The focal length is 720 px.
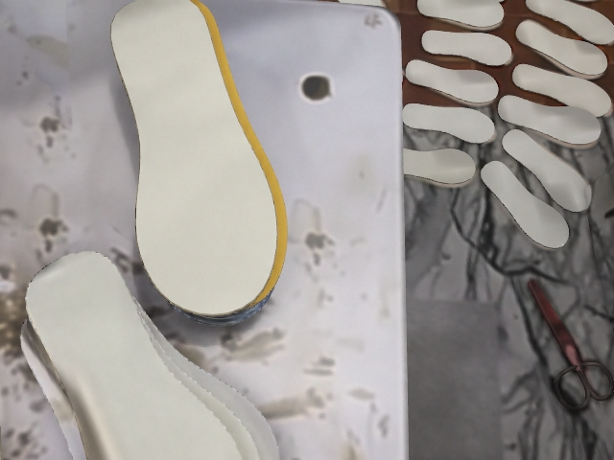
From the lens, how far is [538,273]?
1.30m

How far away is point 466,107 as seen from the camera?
1.40 metres

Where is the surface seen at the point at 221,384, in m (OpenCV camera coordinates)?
(-0.047, 0.085, 0.396)

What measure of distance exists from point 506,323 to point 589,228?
25.5cm

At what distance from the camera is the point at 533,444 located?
47.15 inches

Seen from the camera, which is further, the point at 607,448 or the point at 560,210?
the point at 560,210

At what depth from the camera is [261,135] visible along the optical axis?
1.511 feet

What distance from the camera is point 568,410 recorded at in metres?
1.22

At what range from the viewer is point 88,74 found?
462mm

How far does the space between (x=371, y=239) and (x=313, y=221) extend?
38mm

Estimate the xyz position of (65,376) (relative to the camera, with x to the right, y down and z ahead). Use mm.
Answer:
(-128, 77, 380)

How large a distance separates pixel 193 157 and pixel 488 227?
3.320ft

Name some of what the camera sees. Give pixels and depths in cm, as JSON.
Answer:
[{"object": "sole", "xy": [435, 40], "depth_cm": 144.0}, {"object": "scissors", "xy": [550, 313], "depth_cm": 126.6}]

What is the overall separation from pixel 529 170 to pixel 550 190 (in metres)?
0.05

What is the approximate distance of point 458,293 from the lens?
1.28 m

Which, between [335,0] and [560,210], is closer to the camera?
[560,210]

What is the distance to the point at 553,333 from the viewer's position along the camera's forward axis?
1.26 meters

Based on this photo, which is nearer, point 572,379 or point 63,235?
point 63,235
